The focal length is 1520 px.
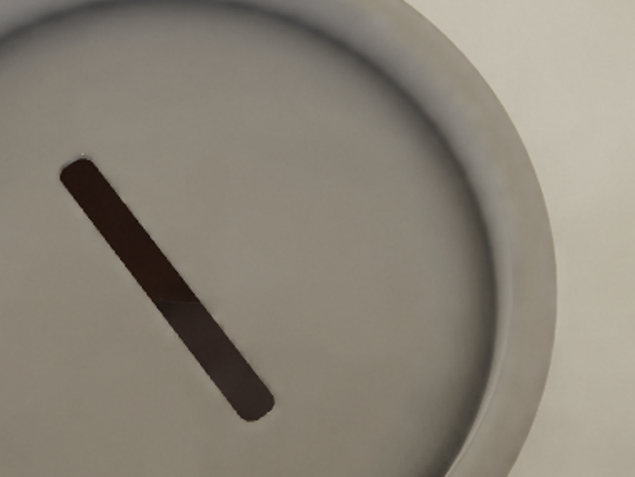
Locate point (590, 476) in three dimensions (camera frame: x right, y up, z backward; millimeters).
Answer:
(43, -38, -247)

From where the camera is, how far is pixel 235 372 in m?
0.240

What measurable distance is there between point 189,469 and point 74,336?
0.017 meters

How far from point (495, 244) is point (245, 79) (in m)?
0.030

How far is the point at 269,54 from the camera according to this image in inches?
6.12

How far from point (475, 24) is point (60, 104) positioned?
139 mm

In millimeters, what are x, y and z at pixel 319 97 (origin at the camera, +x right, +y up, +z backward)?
(0, 14, -154)

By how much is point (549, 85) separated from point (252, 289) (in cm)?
13.9

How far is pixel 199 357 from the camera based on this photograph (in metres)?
0.240

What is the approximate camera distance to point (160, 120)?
0.498 feet

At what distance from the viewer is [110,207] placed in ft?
0.691

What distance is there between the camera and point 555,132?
0.269 m

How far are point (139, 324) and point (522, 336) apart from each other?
0.117 feet

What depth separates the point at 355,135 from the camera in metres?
0.153

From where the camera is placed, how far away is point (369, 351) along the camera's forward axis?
0.474 ft

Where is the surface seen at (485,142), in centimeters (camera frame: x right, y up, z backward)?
(1.6, 0.9, -14.5)

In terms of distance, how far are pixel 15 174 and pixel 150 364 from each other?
2.4cm

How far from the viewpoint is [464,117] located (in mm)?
147
